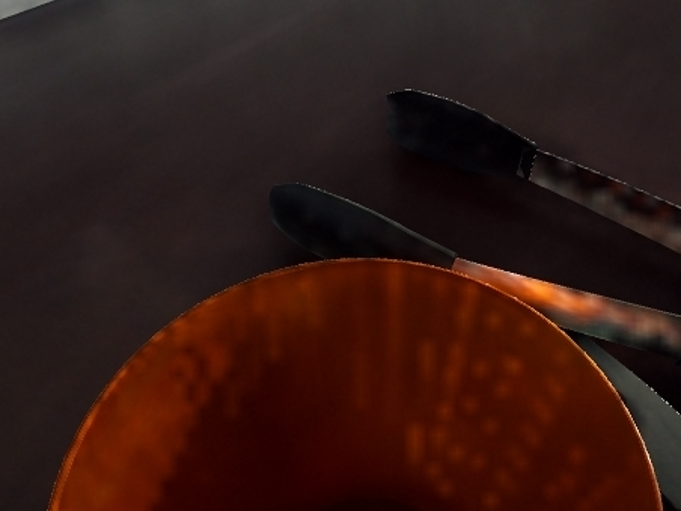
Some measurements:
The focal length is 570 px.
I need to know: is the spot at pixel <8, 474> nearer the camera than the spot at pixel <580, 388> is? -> nope
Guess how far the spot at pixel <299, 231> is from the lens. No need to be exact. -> around 8in
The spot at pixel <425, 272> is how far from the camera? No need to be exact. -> around 4in
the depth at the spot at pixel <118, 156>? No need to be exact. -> around 11in
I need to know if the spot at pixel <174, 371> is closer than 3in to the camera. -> nope
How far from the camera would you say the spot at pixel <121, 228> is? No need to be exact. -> around 10in
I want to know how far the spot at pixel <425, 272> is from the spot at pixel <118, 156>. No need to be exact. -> around 9in
